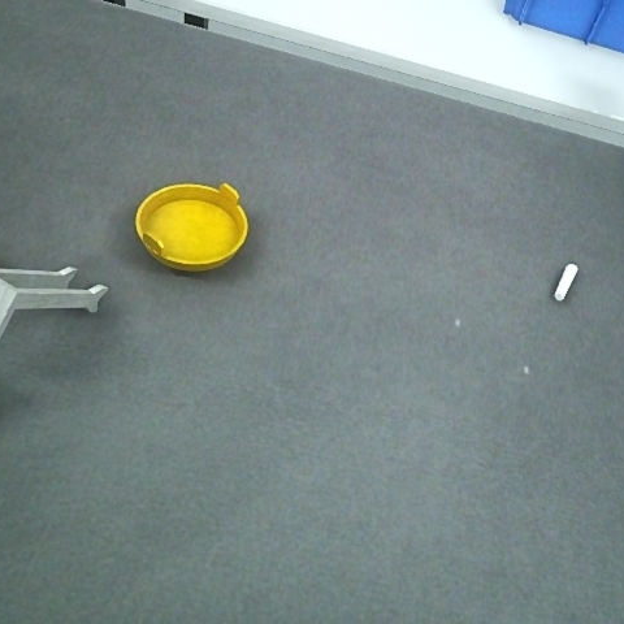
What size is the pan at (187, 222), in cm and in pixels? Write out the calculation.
Actual size ≈ 8.7 cm
Edges: (136, 229), (248, 226)
Size in pixels = √((248 − 136)² + (229 − 226)²) = 112 px
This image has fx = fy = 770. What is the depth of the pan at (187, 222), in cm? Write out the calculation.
Depth = focal length × actual size / size in pixels = 770 × 8.7 / 112 = 59.8 cm
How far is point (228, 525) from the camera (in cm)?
51.2
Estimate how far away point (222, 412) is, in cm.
56.1
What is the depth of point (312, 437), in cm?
56.6
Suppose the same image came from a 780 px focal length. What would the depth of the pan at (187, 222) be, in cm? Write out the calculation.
Depth = focal length × actual size / size in pixels = 780 × 8.7 / 112 = 60.6 cm
